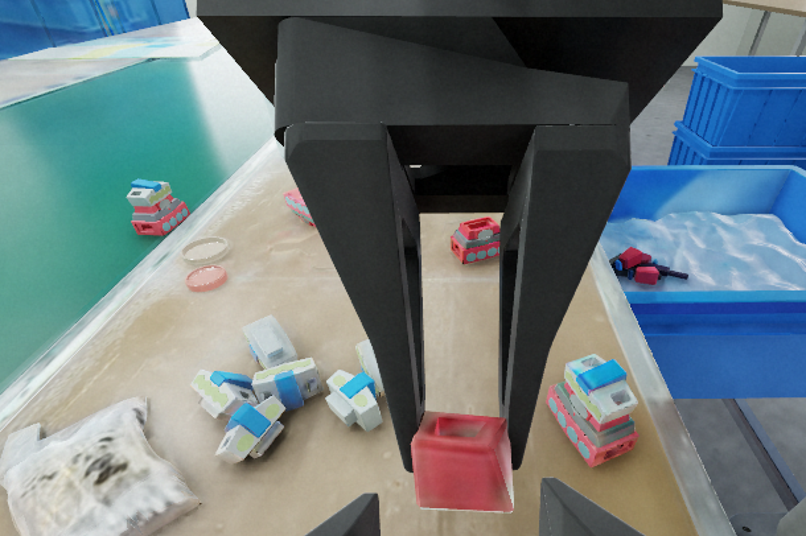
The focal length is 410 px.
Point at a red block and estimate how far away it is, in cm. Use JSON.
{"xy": [467, 469], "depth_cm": 8.9}
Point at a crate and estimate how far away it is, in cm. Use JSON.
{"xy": [798, 329], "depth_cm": 54.3}
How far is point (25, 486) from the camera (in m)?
0.203
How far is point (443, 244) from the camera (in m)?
0.409
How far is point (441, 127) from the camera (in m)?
0.080
